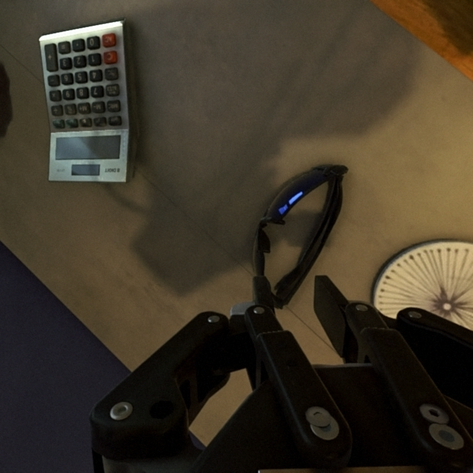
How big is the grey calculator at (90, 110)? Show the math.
Real size ~ 14.4 cm
Endpoints: (85, 24), (95, 182)
Size in pixels = sqrt((95 - 85)**2 + (182 - 24)**2) = 158 px
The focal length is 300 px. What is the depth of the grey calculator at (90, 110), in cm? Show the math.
Distance from the camera = focal length * real size / size in pixels = 300 * 14.4 / 158 = 27.3 cm
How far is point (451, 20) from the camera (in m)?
0.770
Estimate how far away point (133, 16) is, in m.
0.272
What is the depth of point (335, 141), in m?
0.242
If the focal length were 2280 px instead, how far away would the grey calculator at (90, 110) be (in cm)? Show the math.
Distance from the camera = focal length * real size / size in pixels = 2280 * 14.4 / 158 = 207.8 cm
